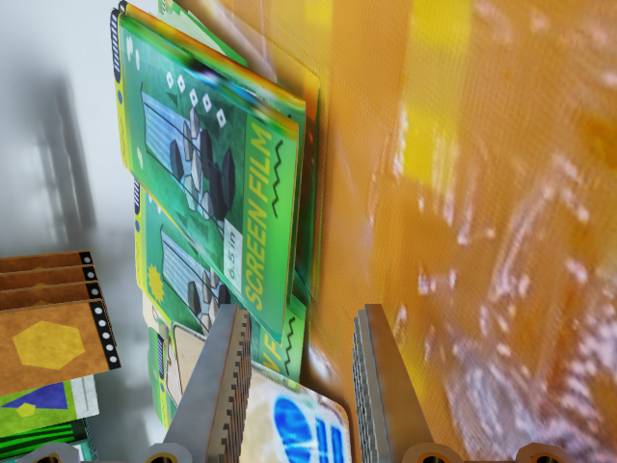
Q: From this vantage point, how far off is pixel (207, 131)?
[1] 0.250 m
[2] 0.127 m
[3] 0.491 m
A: [1] 0.250 m
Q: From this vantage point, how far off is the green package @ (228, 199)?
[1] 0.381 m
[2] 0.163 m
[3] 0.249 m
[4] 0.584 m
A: [3] 0.249 m
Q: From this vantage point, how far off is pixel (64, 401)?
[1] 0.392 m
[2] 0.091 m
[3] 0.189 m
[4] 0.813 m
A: [4] 0.813 m
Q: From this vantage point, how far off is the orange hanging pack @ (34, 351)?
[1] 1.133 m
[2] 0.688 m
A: [2] 0.688 m
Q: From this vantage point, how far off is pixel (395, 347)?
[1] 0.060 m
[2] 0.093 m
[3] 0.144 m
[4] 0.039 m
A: [3] 0.144 m
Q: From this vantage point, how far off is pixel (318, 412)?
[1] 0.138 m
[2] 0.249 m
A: [2] 0.249 m
